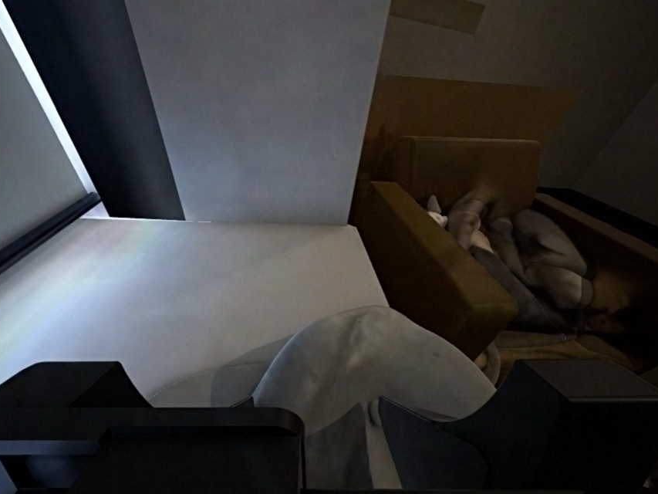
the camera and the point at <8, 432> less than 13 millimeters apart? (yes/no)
no
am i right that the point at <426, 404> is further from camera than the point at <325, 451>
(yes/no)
yes
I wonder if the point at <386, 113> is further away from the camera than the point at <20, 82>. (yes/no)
yes
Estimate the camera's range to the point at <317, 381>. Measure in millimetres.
136 millimeters
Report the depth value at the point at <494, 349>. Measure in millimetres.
667 millimeters
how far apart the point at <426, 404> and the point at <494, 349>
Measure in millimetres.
642 millimeters
